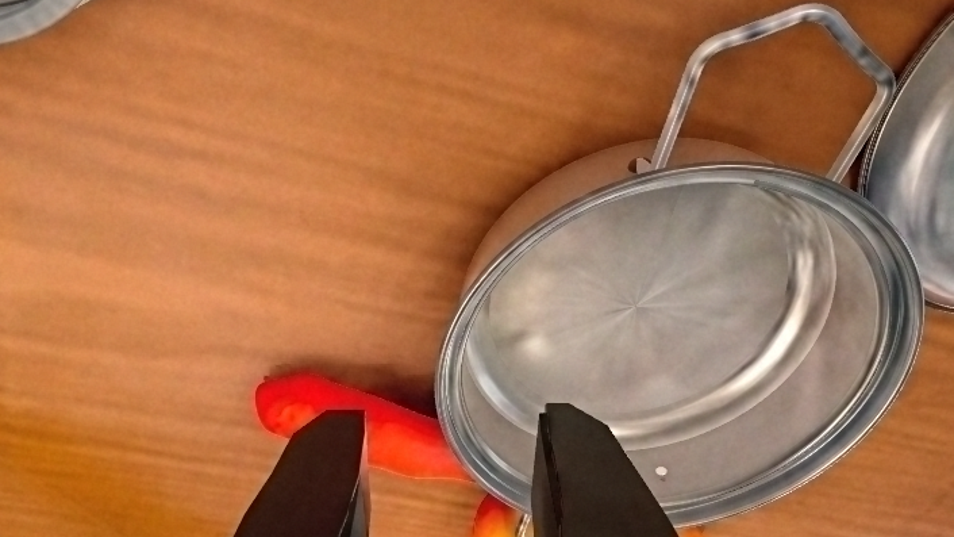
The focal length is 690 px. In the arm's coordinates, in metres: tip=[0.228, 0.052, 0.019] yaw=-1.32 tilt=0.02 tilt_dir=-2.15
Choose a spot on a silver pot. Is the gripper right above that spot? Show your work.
Silver pot: at (758, 364)
Spot straight below the gripper: (448, 384)
Offset right in the picture ~ 0.083 m
Offset up in the picture ~ -0.017 m, after correcting for the viewing angle (in raw pixels, the point is above the landing spot)
Picture right, in the arm's axes = (cos(yaw), sin(yaw)) = (cos(-1.32), sin(-1.32)) = (0.248, -0.969)
Picture up, in the arm's axes = (-sin(yaw), cos(yaw)) = (0.969, 0.248)
Move = offset right * picture right + offset up * picture up = 0.083 * (0.248, -0.969) + (-0.017) * (0.969, 0.248) = (0.004, -0.085) m
New position = tip + move = (0.228, 0.052) + (0.004, -0.085) = (0.232, -0.033) m
Distance to move = sqrt(0.004**2 + (-0.085)**2) = 0.085 m
Lined up (within 0.02 m)? 0.085 >= 0.02, so no
